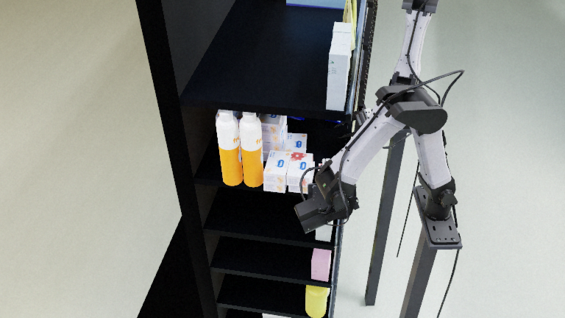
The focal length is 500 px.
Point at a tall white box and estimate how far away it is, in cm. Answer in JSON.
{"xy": [346, 37], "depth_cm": 116.8}
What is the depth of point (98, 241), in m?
2.707
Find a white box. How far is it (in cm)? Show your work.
Location: (341, 68)
Opposite edges: (334, 110), (340, 44)
Apparent span = sqrt((340 - 334)^2 + (110 - 44)^2) = 66 px
Real span: about 15.7 cm
Distance from the camera = focal length * real span / apparent span = 500 * 15.7 / 66 = 118.9 cm
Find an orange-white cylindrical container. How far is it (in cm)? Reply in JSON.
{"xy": [232, 158], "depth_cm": 134.9}
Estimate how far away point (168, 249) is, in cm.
252.3
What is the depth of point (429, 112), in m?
0.998
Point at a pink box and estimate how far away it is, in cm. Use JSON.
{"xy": [321, 264], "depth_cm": 161.4}
